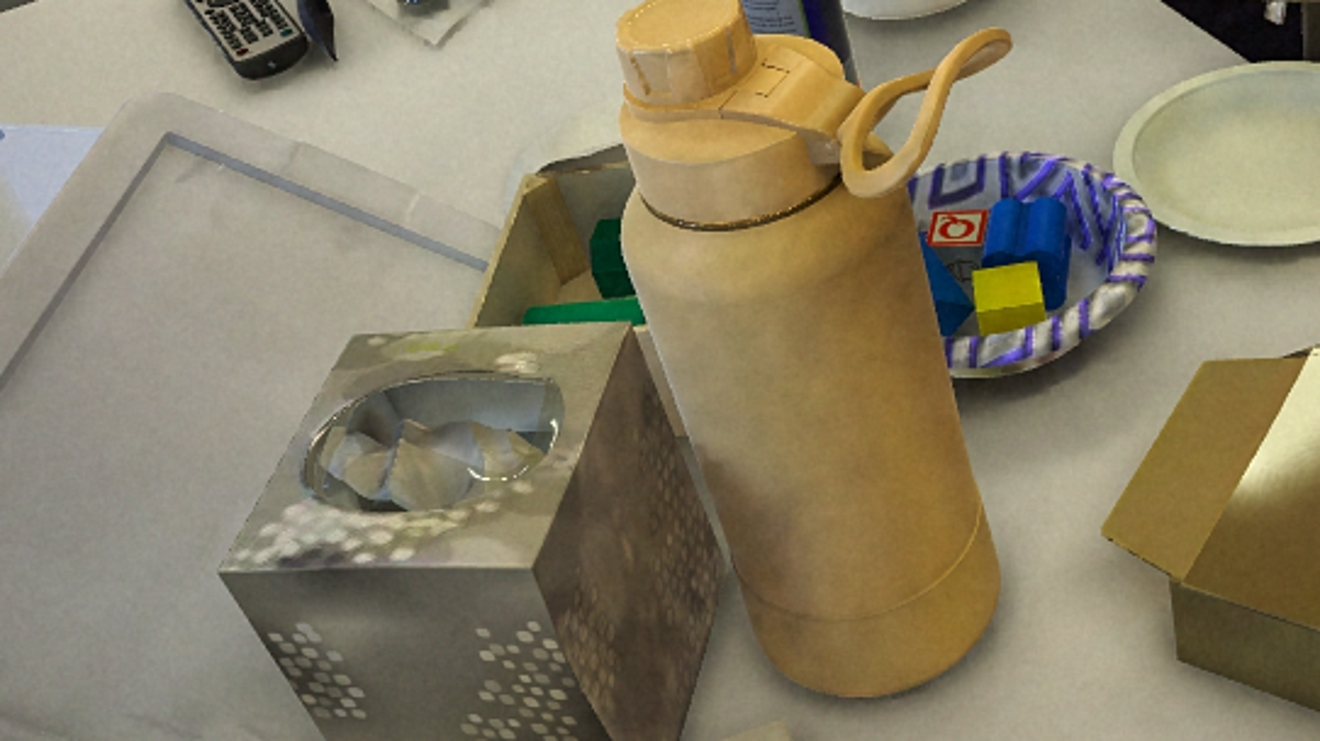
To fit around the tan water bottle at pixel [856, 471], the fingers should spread 8.9 centimetres.
